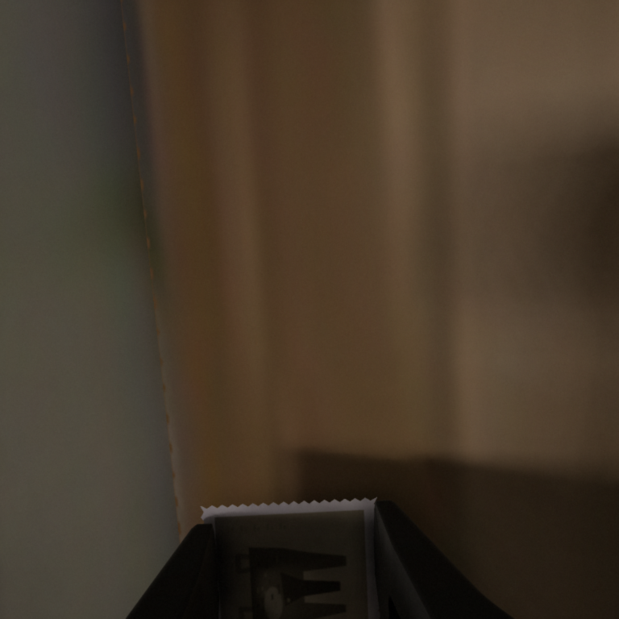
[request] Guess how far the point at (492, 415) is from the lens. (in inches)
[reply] approx. 4.8 in
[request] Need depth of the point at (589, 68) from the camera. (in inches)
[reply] approx. 4.2 in
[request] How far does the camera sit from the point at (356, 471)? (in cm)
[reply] approx. 13.8 cm
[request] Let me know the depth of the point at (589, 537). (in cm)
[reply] approx. 11.7 cm
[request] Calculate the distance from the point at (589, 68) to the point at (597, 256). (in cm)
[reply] approx. 3.1 cm
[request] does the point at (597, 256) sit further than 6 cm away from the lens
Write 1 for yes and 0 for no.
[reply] 1
